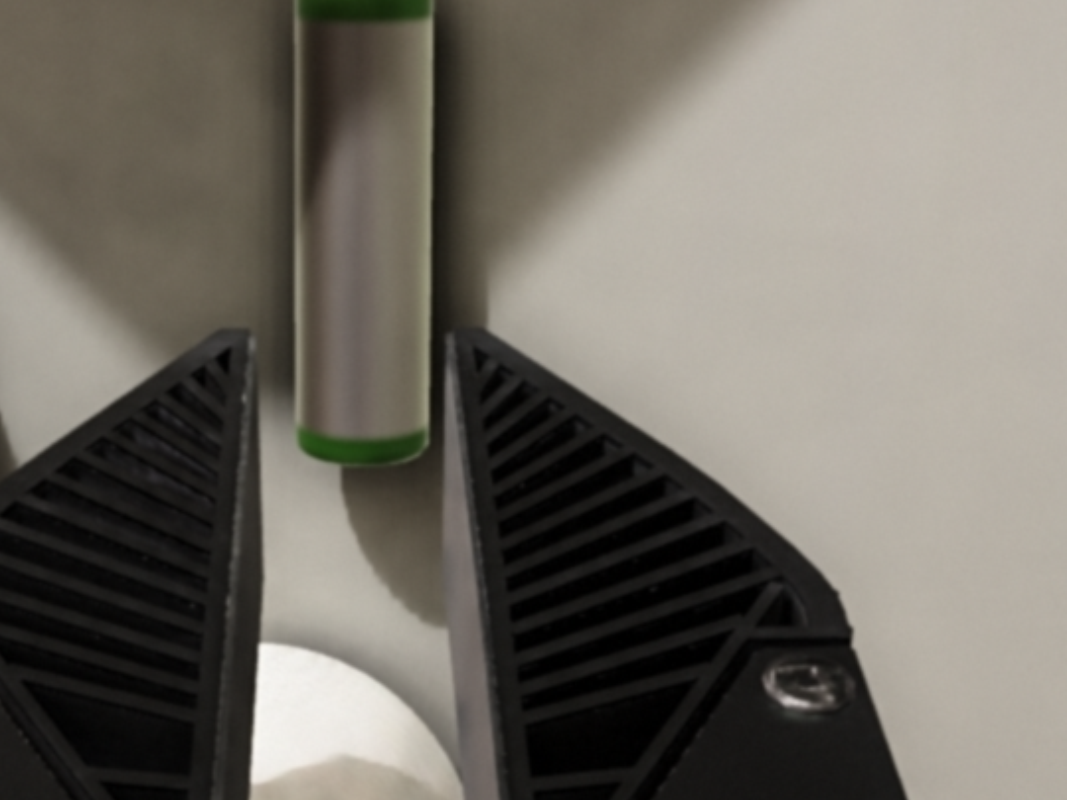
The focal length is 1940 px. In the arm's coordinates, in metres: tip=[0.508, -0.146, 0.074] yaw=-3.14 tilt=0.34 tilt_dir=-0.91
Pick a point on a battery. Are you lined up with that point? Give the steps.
Battery: at (376, 24)
Going straight down, the gripper lands at: (400, 387)
Gap right in the image ≈ -0.003 m
Gap up in the image ≈ 0.037 m
Image right, in the arm's axes = (cos(yaw), sin(yaw)) = (cos(-3.14), sin(-3.14)) = (-1.000, -0.002)
Image up, in the arm's axes = (-sin(yaw), cos(yaw)) = (0.002, -1.000)
Move = gap right * image right + gap up * image up = -0.003 * (-1.000, -0.002) + 0.037 * (0.002, -1.000) = (0.003, -0.037) m
Target = tip + move = (0.508, -0.146) + (0.003, -0.037) = (0.511, -0.183) m
Distance to move = sqrt(0.003^2 + (-0.037)^2) = 0.037 m
Lined up (within 0.02 m)? 0.037 >= 0.02, so no
